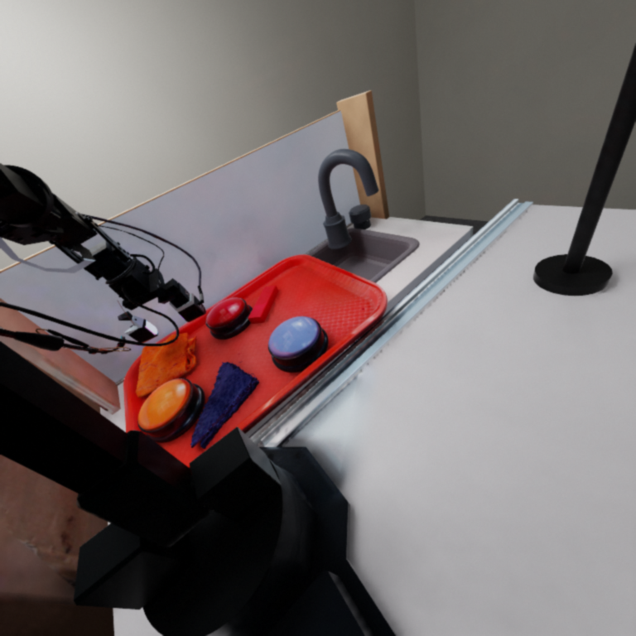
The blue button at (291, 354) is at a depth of 12.8 in.
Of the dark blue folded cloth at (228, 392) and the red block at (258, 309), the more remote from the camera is the red block.
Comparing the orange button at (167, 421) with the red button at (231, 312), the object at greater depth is the red button.
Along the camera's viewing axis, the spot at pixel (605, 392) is 9.1 in out.
